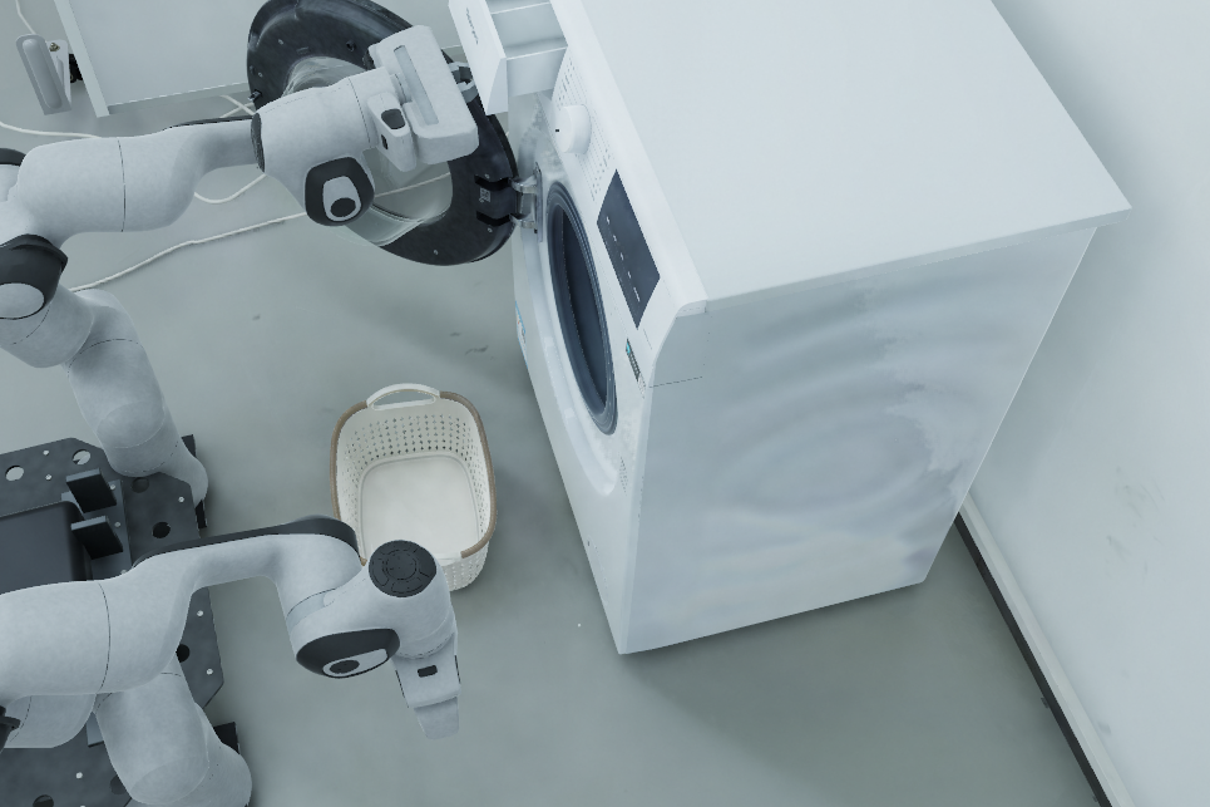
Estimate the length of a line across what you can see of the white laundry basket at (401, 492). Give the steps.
Real size ≈ 24.4 cm
Opposite edges: (329, 487), (494, 487)
Apparent size = 494 - 329 = 165 px
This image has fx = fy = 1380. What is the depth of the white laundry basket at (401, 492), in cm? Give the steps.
Depth = focal length * real size / apparent size = 1380 * 24.4 / 165 = 204.1 cm
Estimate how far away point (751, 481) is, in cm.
167.4
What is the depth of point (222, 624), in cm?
209.7
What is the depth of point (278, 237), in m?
2.534
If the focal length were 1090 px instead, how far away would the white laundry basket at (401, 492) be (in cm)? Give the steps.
Depth = focal length * real size / apparent size = 1090 * 24.4 / 165 = 161.2 cm
